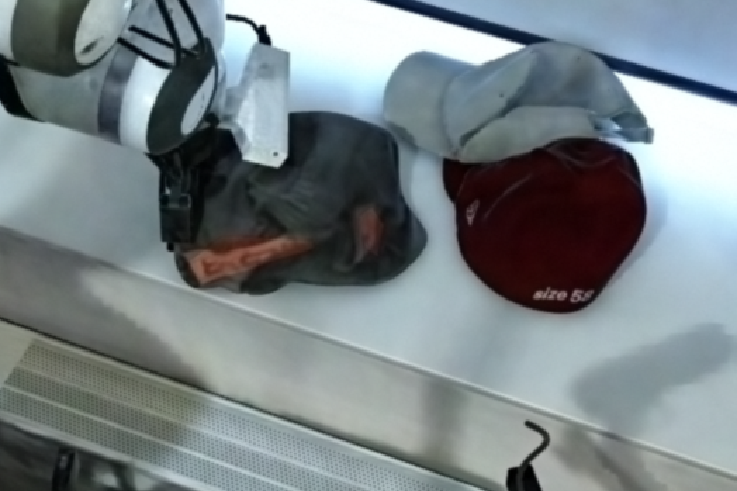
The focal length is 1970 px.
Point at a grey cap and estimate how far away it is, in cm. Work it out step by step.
Pixel: (440, 114)
Opposite edges: (382, 112), (630, 93)
Span in pixels = √((630 - 382)² + (112 - 93)²) = 249 px
Real span ≈ 25.7 cm
Distance from the camera = focal length × real span / span in pixels = 1970 × 25.7 / 249 = 203.3 cm
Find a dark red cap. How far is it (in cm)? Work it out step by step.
Pixel: (549, 262)
Opposite edges: (458, 243), (646, 212)
Span in pixels = √((646 - 458)² + (243 - 212)²) = 191 px
Real span ≈ 18.9 cm
Distance from the camera = focal length × real span / span in pixels = 1970 × 18.9 / 191 = 194.9 cm
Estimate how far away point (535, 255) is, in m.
1.869
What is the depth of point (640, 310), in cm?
191.6
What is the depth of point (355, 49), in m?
2.159
